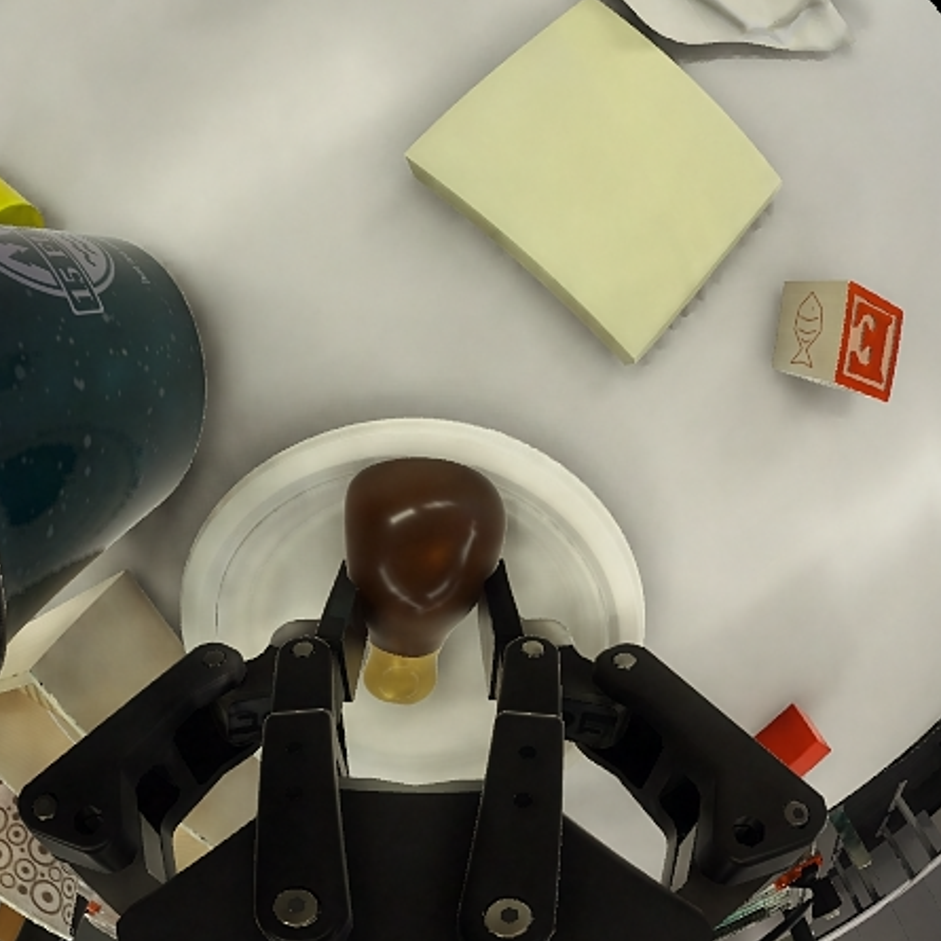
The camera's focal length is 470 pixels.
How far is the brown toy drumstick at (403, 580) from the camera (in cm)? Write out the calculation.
Physical size ≈ 3.5 cm
Endpoints: (354, 583), (490, 576)
Size in the image = √((490 - 354)² + (583 - 576)²) = 136 px
Depth = focal length × physical size / size in the image = 470 × 3.5 / 136 = 12.1 cm
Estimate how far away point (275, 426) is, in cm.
13.3
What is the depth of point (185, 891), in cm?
4.2
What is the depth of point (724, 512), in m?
0.14
